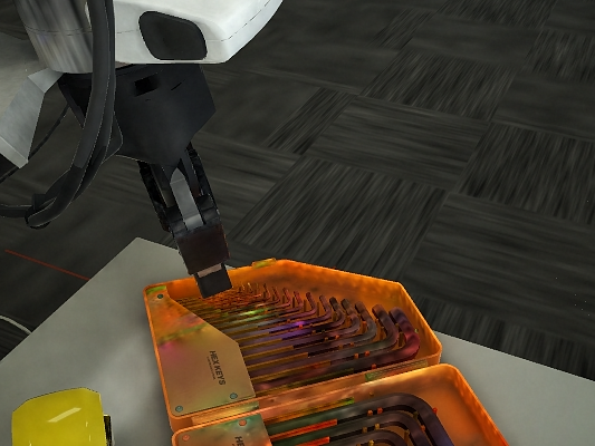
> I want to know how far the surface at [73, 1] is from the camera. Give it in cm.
~32 cm.
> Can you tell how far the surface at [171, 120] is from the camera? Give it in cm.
~37 cm.
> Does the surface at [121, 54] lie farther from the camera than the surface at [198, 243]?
Nope.
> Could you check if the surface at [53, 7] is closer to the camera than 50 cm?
Yep.
